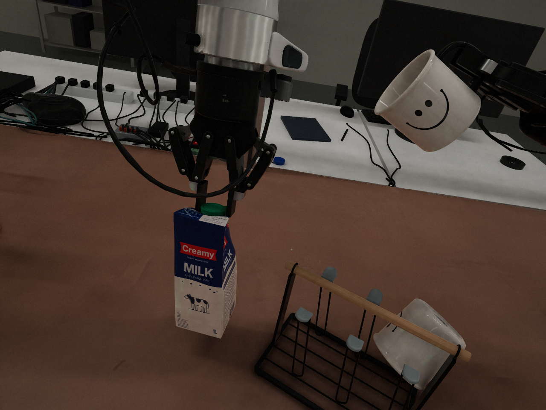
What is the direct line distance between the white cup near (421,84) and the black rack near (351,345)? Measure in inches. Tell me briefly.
That's roughly 12.5 in.
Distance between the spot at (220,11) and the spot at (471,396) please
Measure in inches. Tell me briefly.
The distance is about 26.0 in.
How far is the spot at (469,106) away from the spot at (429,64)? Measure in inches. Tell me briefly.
Estimated: 2.7 in.
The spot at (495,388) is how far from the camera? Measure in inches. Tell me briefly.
Approximately 23.6 in.
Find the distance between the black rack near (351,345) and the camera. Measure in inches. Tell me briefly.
Approximately 17.5 in.
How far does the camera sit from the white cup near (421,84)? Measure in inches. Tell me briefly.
15.9 in, roughly.
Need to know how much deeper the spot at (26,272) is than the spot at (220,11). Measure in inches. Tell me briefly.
Close to 11.4 in.
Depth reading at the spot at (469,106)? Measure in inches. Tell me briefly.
It's about 16.3 in away.
